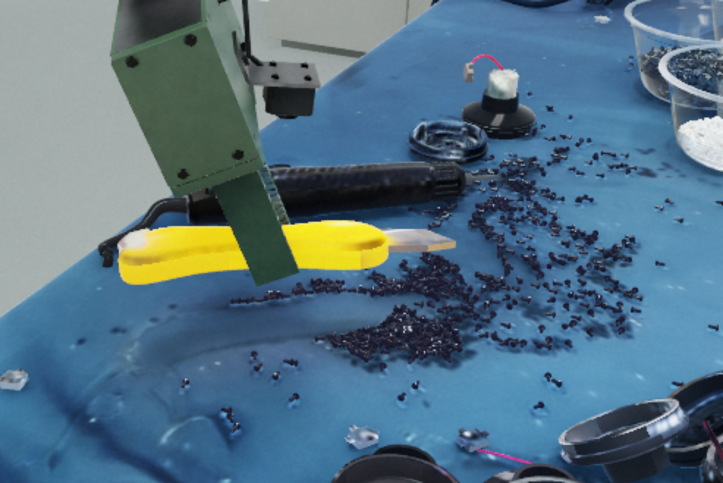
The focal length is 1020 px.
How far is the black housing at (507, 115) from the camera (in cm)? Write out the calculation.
True size ≈ 6.0 cm
Edges: (462, 112), (535, 118)
Apparent size = √((535 − 462)² + (118 − 112)²) = 73 px
Distance = focal length × true size / apparent size = 1020 × 6.0 / 73 = 83.8 cm
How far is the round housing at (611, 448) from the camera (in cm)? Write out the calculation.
True size ≈ 5.6 cm
Edges: (569, 463), (688, 423)
Apparent size = √((688 − 569)² + (463 − 423)²) = 126 px
Distance = focal length × true size / apparent size = 1020 × 5.6 / 126 = 45.3 cm
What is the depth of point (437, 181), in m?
0.718
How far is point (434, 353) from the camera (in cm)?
57.7
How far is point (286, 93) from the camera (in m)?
0.502
